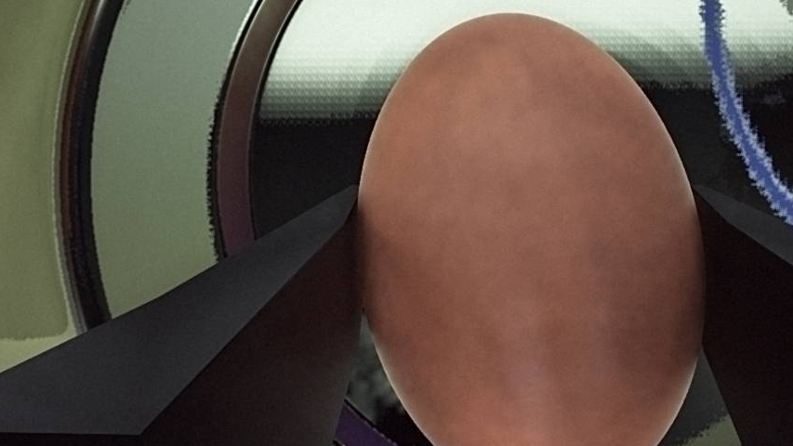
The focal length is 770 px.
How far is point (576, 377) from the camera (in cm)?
7.8
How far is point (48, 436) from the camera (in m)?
0.039
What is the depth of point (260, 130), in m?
0.152
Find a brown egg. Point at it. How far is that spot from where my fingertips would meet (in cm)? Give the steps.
Where the fingertips would meet: at (524, 227), depth: about 10.5 cm
Brown egg: at (564, 381), depth: about 7.8 cm
Forward = object depth - fingertip depth = 7.8 - 10.5 = -2.7 cm
Right of the fingertips: about 0.2 cm
Down from the fingertips: about 1.4 cm
Straight-line distance = sqrt(forward^2 + right^2 + down^2) = sqrt((-2.7)^2 + 0.2^2 + 1.4^2) = 3.0 cm
